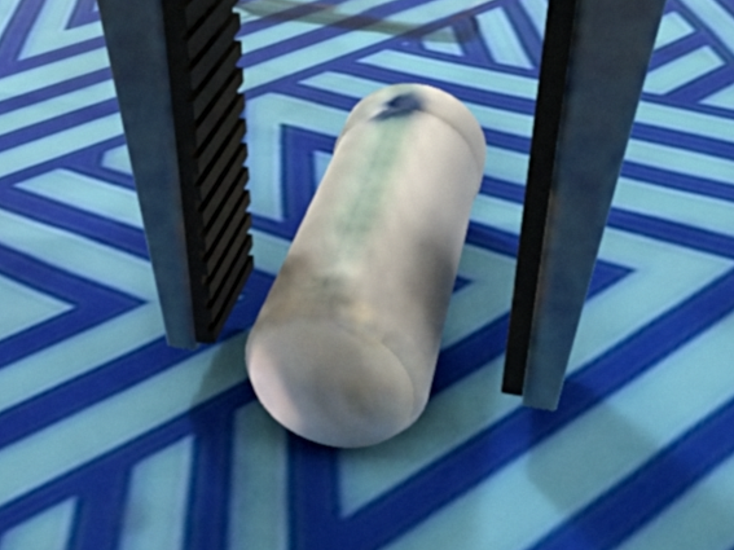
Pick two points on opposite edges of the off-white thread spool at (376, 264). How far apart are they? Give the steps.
Real size ~ 2.5 cm
Edges: (292, 244), (454, 284)
Size in the image = sqrt((454 - 292)**2 + (284 - 244)**2) = 167 px
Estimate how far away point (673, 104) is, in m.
0.231
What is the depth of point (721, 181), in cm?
20.3
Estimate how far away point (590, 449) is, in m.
0.145
